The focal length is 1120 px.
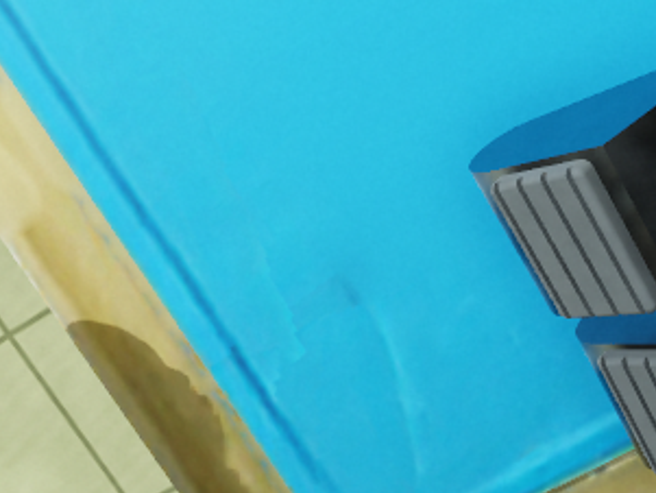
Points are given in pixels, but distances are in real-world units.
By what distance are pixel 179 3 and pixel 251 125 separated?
0.020 m

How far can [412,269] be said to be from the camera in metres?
0.173

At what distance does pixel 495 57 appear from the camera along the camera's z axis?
0.541 feet

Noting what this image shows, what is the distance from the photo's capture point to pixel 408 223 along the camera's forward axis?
17.1 cm

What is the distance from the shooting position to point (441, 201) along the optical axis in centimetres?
17.0

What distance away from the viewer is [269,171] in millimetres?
170

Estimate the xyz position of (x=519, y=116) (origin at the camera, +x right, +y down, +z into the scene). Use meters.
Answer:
(0.027, -0.019, 0.167)

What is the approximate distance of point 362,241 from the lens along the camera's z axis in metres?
0.172

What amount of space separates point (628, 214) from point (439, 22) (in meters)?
0.047

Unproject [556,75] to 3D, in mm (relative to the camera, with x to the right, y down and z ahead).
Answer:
(32, -24, 165)

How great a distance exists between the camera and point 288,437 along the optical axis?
7.11 inches

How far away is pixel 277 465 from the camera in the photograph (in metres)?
0.182

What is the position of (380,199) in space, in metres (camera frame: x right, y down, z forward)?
(0.008, -0.007, 0.170)

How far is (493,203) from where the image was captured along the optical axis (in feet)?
0.473

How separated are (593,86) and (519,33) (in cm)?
1.3
